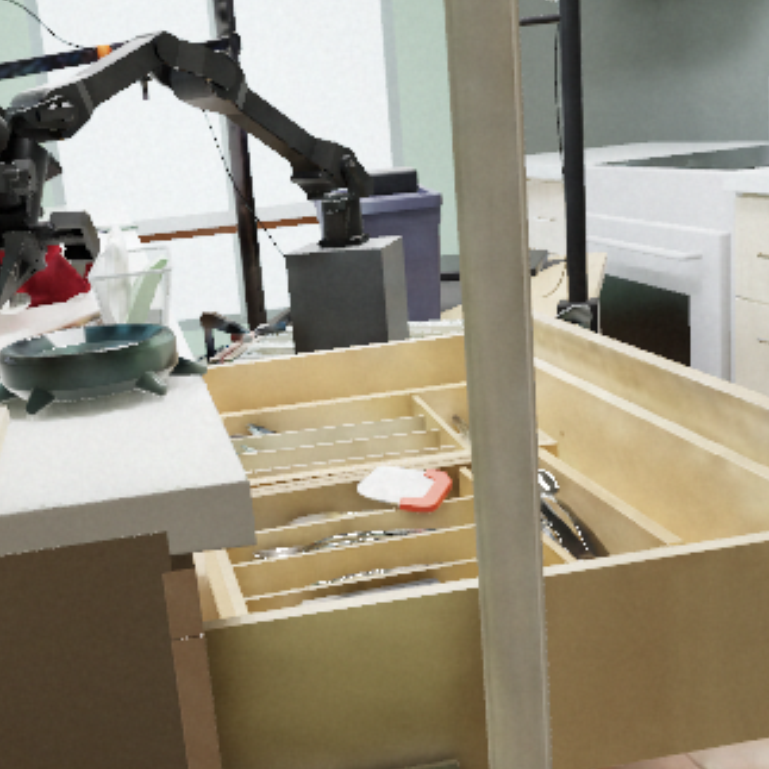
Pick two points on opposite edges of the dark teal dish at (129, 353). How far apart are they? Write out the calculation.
Real span: about 12.5 cm
Opposite edges: (0, 380), (178, 351)
Span in the image = sqrt((178 - 0)^2 + (380 - 351)^2) = 180 px
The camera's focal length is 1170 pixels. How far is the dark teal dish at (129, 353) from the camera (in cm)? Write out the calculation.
Distance = focal length * real span / span in the image = 1170 * 12.5 / 180 = 81.2 cm
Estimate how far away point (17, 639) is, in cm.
59.6
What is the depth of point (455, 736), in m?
0.69
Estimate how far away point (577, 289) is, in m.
2.04
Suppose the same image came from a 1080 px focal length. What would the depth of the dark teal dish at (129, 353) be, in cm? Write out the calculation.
Distance = focal length * real span / span in the image = 1080 * 12.5 / 180 = 75.0 cm
